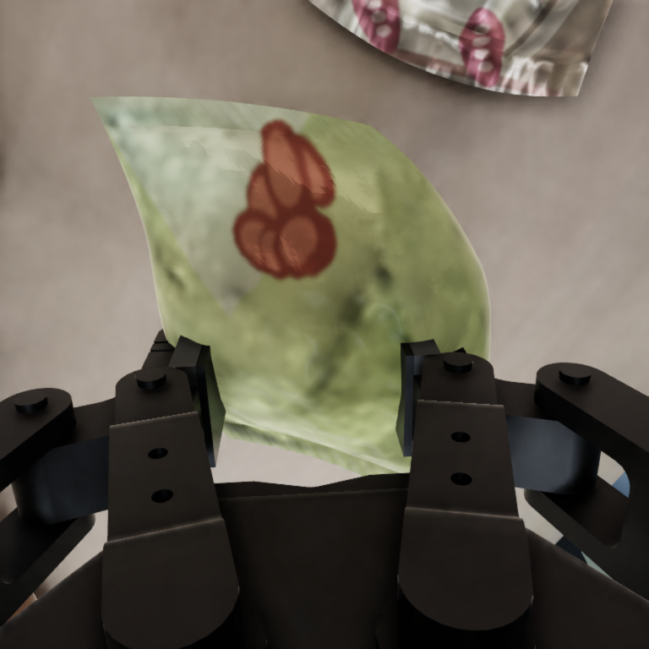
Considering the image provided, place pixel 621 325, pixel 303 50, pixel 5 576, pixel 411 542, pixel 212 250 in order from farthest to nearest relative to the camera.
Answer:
pixel 621 325, pixel 303 50, pixel 212 250, pixel 5 576, pixel 411 542

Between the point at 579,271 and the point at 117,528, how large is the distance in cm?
19.3

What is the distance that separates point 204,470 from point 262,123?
75 mm

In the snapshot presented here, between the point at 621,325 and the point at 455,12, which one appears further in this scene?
the point at 621,325

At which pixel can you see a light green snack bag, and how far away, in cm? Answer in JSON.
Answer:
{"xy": [309, 266], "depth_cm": 12.2}

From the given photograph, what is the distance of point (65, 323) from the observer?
228mm

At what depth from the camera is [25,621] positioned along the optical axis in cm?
6.8

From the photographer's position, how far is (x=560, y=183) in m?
0.21

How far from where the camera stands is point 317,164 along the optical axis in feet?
0.42

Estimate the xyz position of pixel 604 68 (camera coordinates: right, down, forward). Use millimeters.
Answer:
(84, -76, 199)

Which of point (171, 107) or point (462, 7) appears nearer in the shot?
point (171, 107)

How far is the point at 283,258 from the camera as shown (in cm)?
12.2

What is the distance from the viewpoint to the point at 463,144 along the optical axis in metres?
0.21

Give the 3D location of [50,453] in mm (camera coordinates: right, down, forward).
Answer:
(-43, 20, 104)

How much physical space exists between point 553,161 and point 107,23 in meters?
0.14

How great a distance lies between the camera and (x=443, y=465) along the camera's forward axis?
0.08 m

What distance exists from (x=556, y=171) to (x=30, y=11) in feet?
0.54

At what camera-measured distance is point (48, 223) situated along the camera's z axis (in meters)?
0.21
